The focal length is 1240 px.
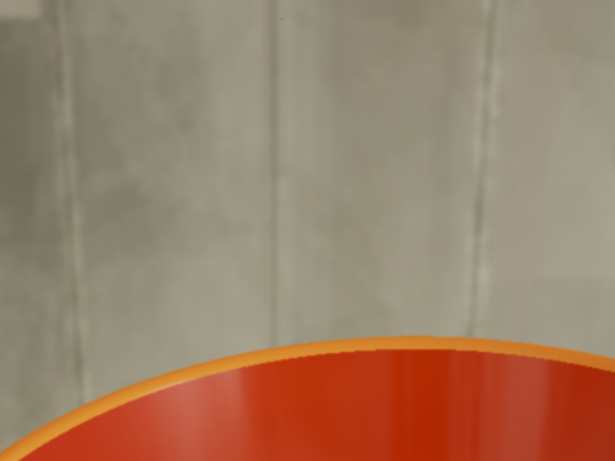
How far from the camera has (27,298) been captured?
1.332 feet

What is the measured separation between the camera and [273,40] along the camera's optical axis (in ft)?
1.23

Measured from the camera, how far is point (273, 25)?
0.37 metres

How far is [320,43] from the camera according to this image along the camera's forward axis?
37.4 centimetres

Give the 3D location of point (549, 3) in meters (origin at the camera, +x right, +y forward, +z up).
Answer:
(0.073, 0.369, 0.068)

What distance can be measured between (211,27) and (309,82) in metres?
0.03

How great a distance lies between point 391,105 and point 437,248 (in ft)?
0.16

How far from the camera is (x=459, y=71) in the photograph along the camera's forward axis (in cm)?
37.7

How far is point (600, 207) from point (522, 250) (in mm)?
29

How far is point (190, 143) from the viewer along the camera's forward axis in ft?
1.27

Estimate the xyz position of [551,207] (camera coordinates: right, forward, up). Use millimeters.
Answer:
(78, 393, 7)

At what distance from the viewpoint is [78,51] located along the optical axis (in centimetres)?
37.6

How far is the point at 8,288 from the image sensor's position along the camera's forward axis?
1.328 ft

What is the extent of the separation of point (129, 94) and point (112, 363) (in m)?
0.09

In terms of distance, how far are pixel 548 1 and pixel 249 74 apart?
93mm

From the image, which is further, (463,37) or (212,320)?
(212,320)

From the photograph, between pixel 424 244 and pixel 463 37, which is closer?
pixel 463 37

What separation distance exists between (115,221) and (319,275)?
67mm

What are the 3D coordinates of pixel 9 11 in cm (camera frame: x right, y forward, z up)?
(-8.8, 37.2, 6.5)

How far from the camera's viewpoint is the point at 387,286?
1.323ft
